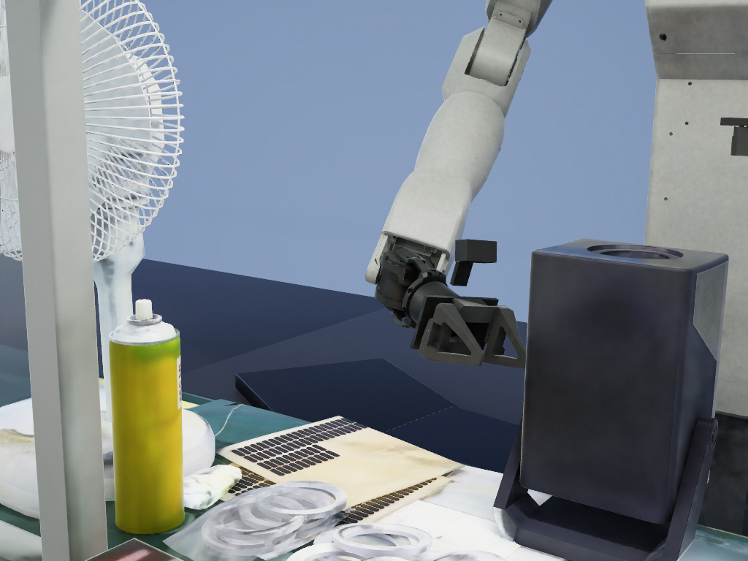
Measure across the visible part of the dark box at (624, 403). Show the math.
Real size ≈ 17.9 cm
Edge pixels: (524, 388), (714, 417)
Size in pixels = √((714 − 524)² + (417 − 388)²) = 192 px
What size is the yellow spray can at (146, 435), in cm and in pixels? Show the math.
Real size ≈ 21.6 cm
Edge pixels: (143, 299), (149, 533)
Size in pixels = √((149 − 143)² + (533 − 299)²) = 234 px
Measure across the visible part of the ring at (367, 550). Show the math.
Real size ≈ 8.4 cm
Edge pixels: (333, 539), (432, 539)
Size in pixels = 432 − 333 = 99 px
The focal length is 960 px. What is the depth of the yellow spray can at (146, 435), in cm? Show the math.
Depth = focal length × real size / size in pixels = 960 × 21.6 / 234 = 88.6 cm
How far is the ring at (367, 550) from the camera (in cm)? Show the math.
Depth = focal length × real size / size in pixels = 960 × 8.4 / 99 = 81.5 cm
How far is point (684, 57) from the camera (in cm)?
107.9
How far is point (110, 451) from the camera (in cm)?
96.2
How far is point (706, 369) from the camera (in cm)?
85.6
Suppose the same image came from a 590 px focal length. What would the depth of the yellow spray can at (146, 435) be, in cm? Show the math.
Depth = focal length × real size / size in pixels = 590 × 21.6 / 234 = 54.5 cm
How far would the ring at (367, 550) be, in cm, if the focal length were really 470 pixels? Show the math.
Depth = focal length × real size / size in pixels = 470 × 8.4 / 99 = 39.9 cm
